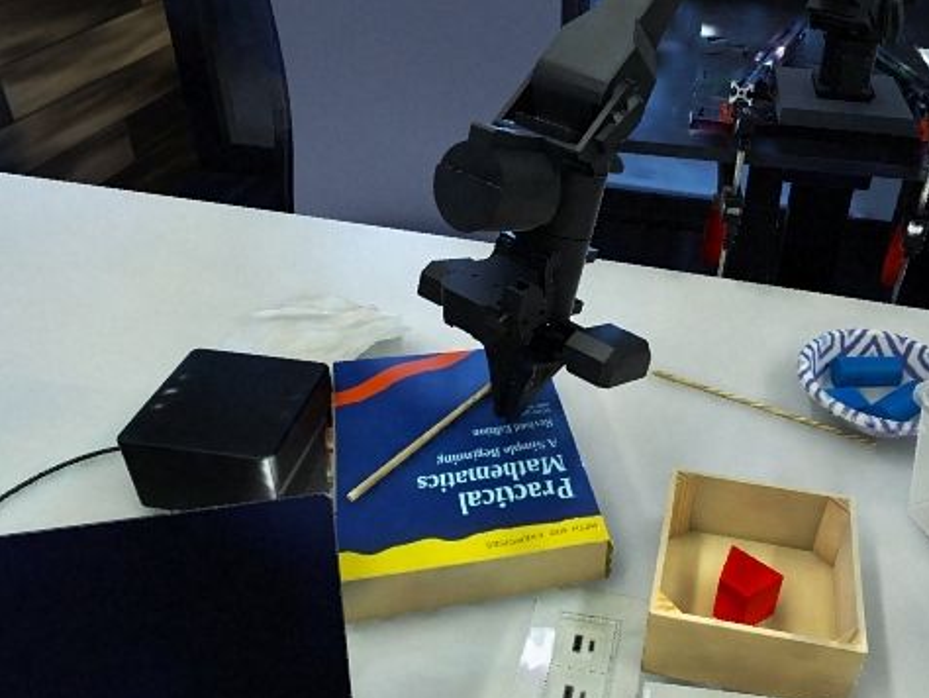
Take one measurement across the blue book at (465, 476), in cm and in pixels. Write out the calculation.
True size ~ 18.3 cm
Edge pixels: (333, 493), (583, 462)
Size in the image = sqrt((583 - 333)**2 + (493 - 462)**2) = 252 px
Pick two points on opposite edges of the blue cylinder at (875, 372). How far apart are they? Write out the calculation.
True size ~ 6.6 cm
Edge pixels: (829, 372), (903, 372)
Size in the image = 903 - 829 = 74 px
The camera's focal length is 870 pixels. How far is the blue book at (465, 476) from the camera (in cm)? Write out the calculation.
Depth = focal length * true size / size in the image = 870 * 18.3 / 252 = 63.2 cm
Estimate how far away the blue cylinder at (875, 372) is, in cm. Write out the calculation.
Depth = focal length * true size / size in the image = 870 * 6.6 / 74 = 77.6 cm
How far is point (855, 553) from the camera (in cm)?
57.7
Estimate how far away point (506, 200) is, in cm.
53.0
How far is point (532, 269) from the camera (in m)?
0.605
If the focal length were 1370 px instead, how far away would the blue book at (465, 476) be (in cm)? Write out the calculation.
Depth = focal length * true size / size in the image = 1370 * 18.3 / 252 = 99.5 cm
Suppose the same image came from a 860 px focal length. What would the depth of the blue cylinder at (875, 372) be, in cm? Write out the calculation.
Depth = focal length * true size / size in the image = 860 * 6.6 / 74 = 76.7 cm
